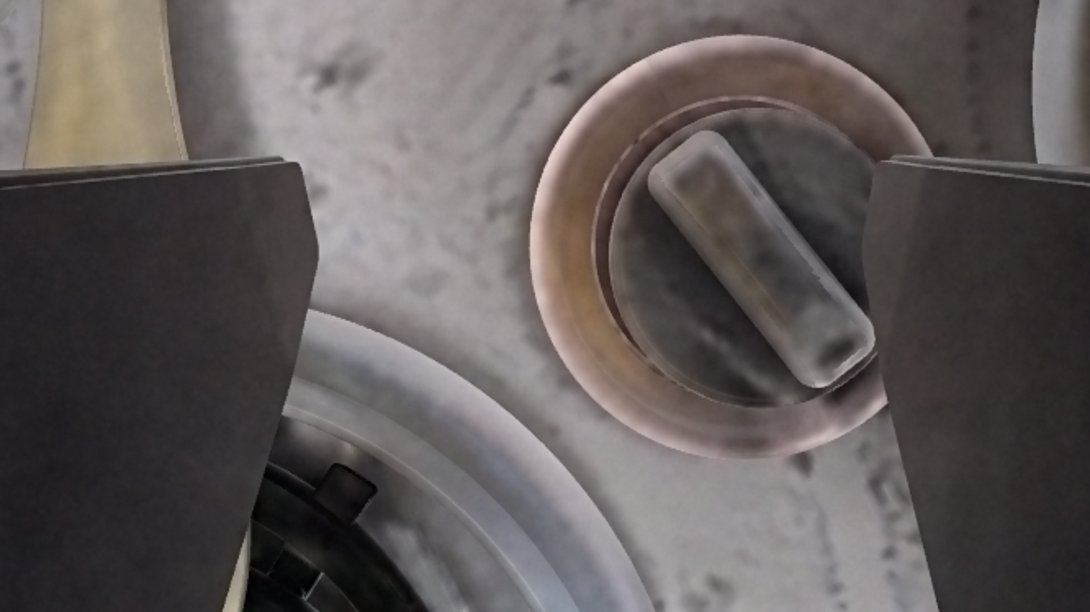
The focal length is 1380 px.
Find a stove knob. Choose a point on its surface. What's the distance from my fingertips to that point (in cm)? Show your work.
Where the fingertips would meet: pixel (588, 202), depth ≈ 11.9 cm
Stove knob: pixel (750, 269), depth ≈ 15.6 cm
Ahead = object depth - fingertip depth = 15.6 - 11.9 = 3.7 cm
Right of the fingertips ≈ 1.7 cm
Down from the fingertips ≈ 0.9 cm
Straight-line distance = sqrt(ahead^2 + right^2 + down^2) = sqrt(3.7^2 + 1.7^2 + 0.9^2) = 4.2 cm
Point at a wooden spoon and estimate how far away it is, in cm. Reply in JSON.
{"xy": [121, 69], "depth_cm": 16.0}
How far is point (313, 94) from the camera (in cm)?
18.0
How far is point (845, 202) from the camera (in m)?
0.166
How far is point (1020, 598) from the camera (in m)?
0.079
